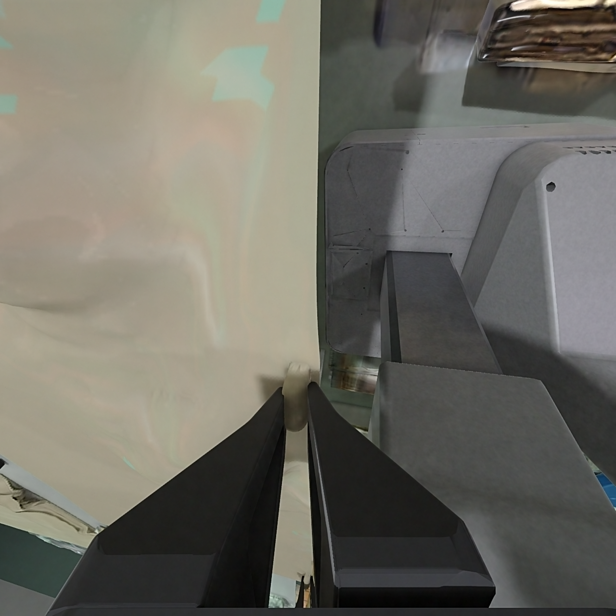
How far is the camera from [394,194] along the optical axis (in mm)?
476

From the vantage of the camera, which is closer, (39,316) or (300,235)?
(300,235)

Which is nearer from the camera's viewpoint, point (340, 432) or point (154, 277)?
point (340, 432)

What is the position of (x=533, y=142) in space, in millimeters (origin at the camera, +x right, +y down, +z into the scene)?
(330, -242, 396)

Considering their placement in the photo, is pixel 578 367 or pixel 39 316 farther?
pixel 578 367

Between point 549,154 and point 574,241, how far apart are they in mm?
115

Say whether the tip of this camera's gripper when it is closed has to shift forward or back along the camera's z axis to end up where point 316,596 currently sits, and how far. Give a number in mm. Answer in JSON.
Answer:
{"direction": "back", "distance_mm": 44}

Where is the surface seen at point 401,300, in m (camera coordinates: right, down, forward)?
(0.142, -0.012, 0.410)

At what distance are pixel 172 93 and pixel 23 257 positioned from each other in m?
0.056

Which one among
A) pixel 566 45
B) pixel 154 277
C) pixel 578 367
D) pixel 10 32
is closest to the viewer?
pixel 10 32

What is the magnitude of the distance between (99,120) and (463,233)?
54.9 cm

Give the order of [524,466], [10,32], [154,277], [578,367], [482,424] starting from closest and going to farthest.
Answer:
[10,32] < [154,277] < [524,466] < [482,424] < [578,367]

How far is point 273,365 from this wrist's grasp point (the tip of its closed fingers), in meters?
0.017

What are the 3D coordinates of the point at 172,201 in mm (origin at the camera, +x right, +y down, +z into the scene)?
(-39, -30, 77)

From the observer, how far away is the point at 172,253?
3.40 inches

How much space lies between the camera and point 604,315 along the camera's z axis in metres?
0.324

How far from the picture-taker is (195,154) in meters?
0.068

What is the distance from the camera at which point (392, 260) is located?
510mm

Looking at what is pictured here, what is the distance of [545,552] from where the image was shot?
15.8 centimetres

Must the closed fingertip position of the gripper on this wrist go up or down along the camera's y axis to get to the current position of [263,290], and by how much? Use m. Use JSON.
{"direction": "up", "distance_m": 0.042}

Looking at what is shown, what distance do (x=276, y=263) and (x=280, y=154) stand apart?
0.029 m

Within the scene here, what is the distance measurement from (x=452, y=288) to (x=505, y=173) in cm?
18.1

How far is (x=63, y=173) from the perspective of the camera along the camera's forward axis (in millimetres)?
66

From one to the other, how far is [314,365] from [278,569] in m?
0.540

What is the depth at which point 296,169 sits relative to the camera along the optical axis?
65 millimetres

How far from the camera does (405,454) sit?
8.44 inches

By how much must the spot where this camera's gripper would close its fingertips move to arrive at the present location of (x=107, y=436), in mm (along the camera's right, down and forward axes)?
(-121, 44, 57)
